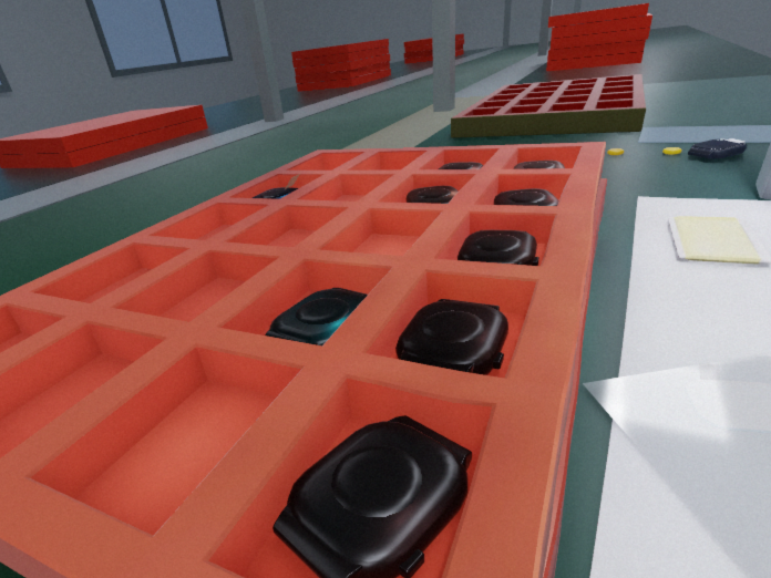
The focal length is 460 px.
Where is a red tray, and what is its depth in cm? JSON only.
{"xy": [610, 115], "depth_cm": 69.0}
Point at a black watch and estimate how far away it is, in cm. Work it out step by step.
Position in the image: (394, 485)
Opposite edges: (325, 455), (429, 545)
Size in the image = √((429 - 325)² + (545 - 455)²) = 138 px
Actual size ≈ 3.9 cm
Depth = focal length × actual size / size in the image = 460 × 3.9 / 138 = 13.0 cm
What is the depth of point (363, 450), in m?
0.136
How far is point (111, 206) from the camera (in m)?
0.688
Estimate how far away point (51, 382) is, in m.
0.205
